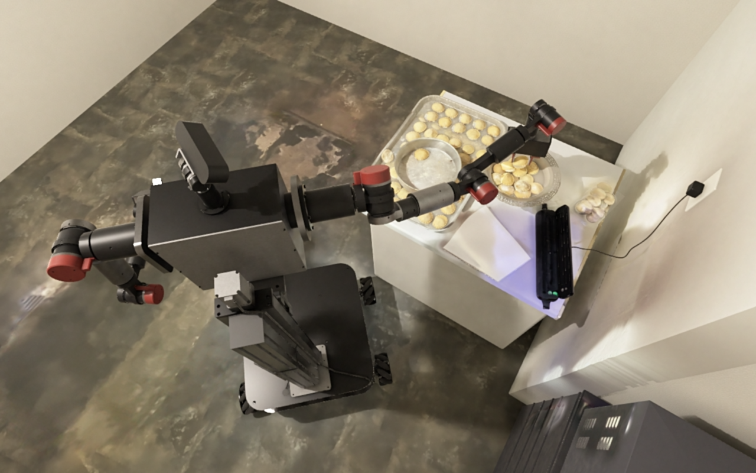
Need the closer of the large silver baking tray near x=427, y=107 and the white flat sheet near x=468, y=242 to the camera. white flat sheet
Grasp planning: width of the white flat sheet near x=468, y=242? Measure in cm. 24
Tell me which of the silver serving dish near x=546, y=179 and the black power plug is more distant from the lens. silver serving dish
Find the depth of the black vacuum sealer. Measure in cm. 147
